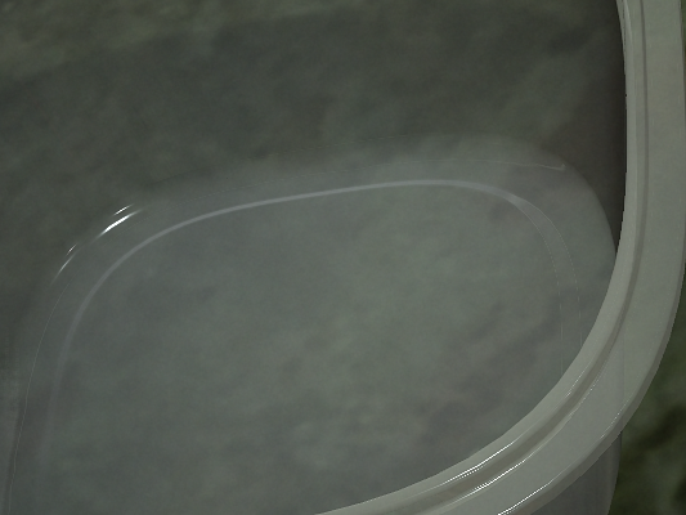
(1) Work out how far pixel (673,388) is from the camera's viewpoint. Answer in centimetres. Digits only.
Solution: 49.7
(2) quick q: pixel (621,477) under 20 centimeters from the cam? Answer yes or no.
Solution: no
(3) Estimate the true distance between pixel (659,386) and pixel (657,500). Answer in centimetres. Digits only.
Solution: 2.7
(4) Given 90 centimeters, is pixel (657,500) nearer the camera than that? Answer yes or no.
Solution: yes
(5) Could you tell me how far apart pixel (650,401) and pixel (621,477) really are in centimetres? Digits only.
Solution: 1.9
(6) How much distance separates the camera from pixel (659,386) in centimetres? Digits only.
Solution: 49.8
(7) distance camera pixel (669,461)
Answer in centimetres. Digits only.
Solution: 48.6
